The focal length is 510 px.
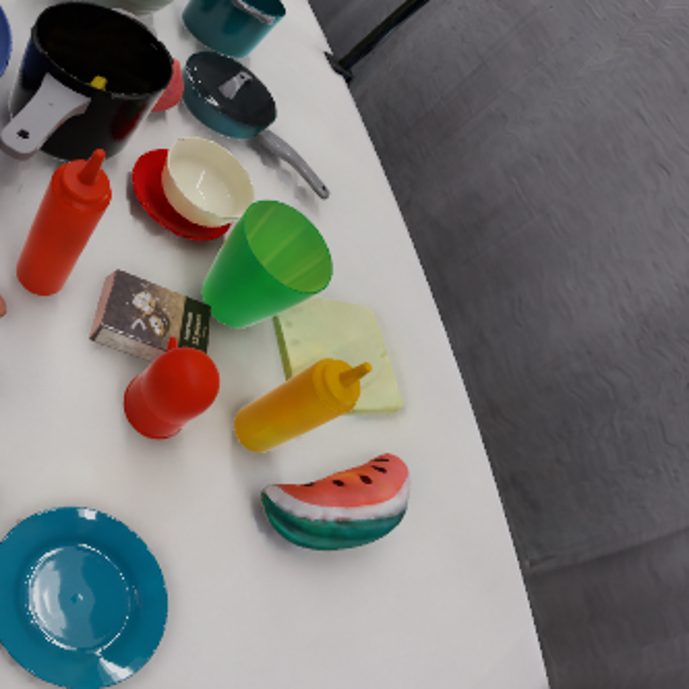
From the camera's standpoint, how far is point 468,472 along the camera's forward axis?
20.14 inches

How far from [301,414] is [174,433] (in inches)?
3.20

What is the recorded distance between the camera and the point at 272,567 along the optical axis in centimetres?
31.4

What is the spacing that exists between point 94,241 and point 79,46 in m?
0.177

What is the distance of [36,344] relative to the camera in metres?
0.266

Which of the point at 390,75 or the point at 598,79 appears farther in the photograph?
the point at 390,75

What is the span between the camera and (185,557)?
277 millimetres

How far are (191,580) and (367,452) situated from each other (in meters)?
0.191

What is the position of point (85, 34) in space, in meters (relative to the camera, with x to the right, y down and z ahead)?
(-0.207, -0.249, 0.324)

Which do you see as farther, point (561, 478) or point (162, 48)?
point (561, 478)

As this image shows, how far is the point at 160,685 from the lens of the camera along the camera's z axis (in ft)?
0.751

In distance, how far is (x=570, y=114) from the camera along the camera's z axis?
70.8 cm

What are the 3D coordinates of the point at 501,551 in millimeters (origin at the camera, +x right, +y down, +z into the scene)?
(165, 217, 494)

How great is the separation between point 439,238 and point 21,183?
2.324ft

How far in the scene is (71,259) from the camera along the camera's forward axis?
0.851 ft

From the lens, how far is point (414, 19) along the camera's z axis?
0.965 meters

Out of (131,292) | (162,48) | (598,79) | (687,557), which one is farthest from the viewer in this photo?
(598,79)
